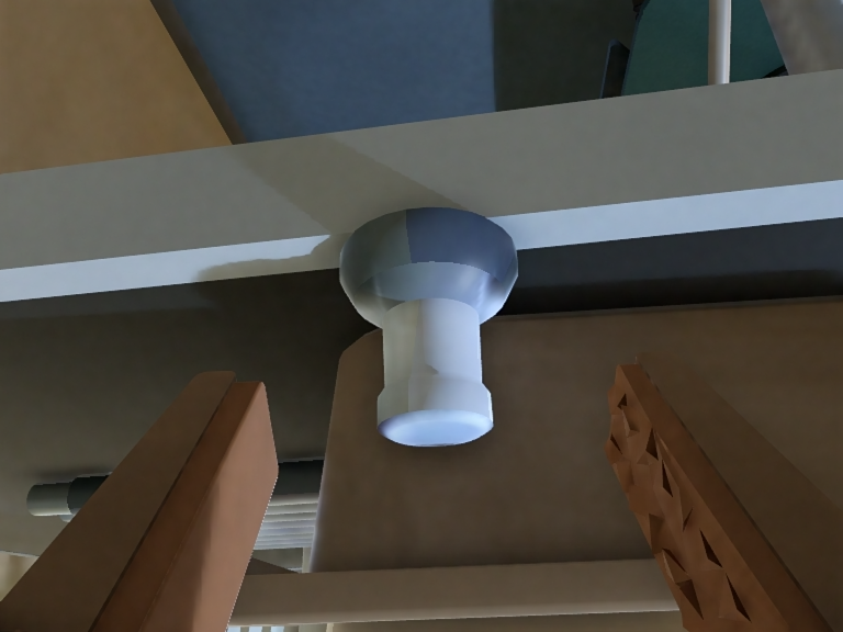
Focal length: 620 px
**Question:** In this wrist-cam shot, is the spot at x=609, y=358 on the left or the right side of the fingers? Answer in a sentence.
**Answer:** Relative to my fingers, the spot at x=609, y=358 is on my right.

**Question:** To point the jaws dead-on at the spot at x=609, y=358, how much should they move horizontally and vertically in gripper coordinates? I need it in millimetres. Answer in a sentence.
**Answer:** To center the spot at x=609, y=358 on the tool axis, the gripper moves 37 mm right and 20 mm down.

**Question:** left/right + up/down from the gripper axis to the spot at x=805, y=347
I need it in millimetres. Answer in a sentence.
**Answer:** To center the spot at x=805, y=347 on the tool axis, the gripper moves 75 mm right and 17 mm down.

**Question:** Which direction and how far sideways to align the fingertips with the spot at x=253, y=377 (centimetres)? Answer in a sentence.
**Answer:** The lateral move that lines the hand up with the spot at x=253, y=377 is 4.8 cm left.

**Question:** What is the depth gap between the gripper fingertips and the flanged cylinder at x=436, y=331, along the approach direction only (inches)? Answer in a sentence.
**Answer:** Counting only the direction the gripper points, the flanged cylinder at x=436, y=331 is ahead of the jaw tips by 1.4 in.

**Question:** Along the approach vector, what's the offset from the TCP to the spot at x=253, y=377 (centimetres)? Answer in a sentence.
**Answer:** The gripper's remaining advance to be level with the spot at x=253, y=377 is 9.2 cm.

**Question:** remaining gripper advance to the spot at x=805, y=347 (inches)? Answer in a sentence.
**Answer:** The forward offset of the spot at x=805, y=347 from the gripper's fingertips along the gripper's pointing direction is 2.1 in.

